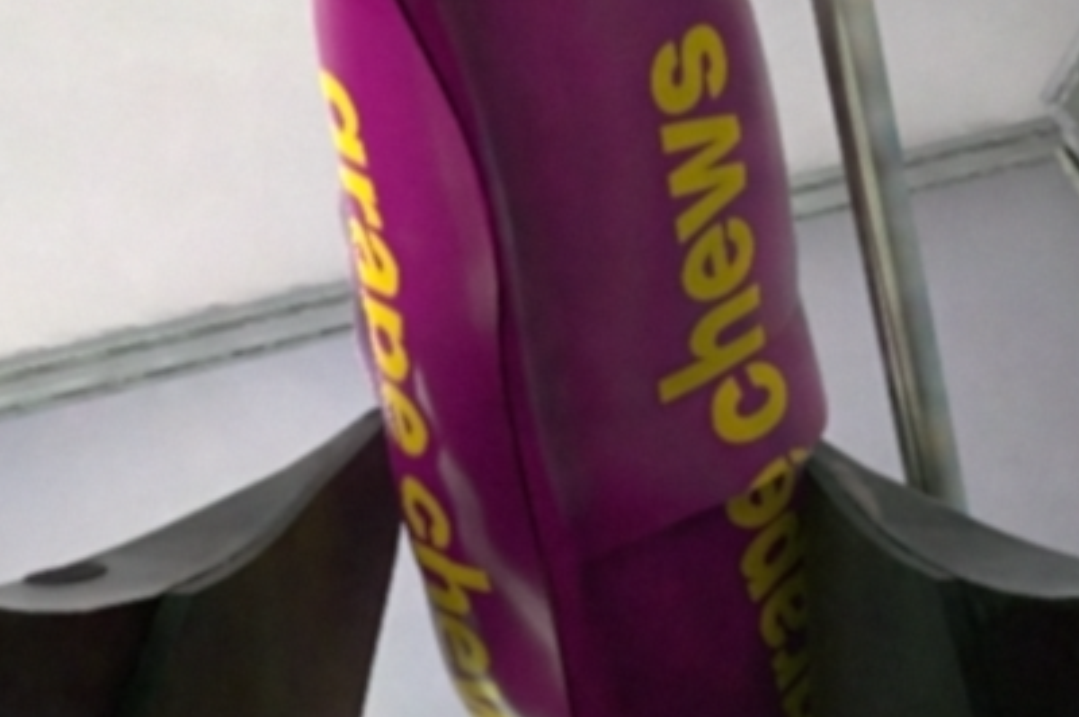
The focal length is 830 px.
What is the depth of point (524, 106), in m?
0.078
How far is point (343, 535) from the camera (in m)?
0.112
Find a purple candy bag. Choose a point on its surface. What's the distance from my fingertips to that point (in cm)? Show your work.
Where the fingertips would meet: pixel (577, 400), depth: about 14.4 cm
Purple candy bag: pixel (565, 508), depth: about 8.2 cm
Forward = object depth - fingertip depth = 8.2 - 14.4 = -6.2 cm
Right of the fingertips: about 0.2 cm
Down from the fingertips: about 0.5 cm
Distance = sqrt(forward^2 + right^2 + down^2) = sqrt((-6.2)^2 + 0.2^2 + 0.5^2) = 6.2 cm
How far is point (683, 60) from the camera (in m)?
0.089
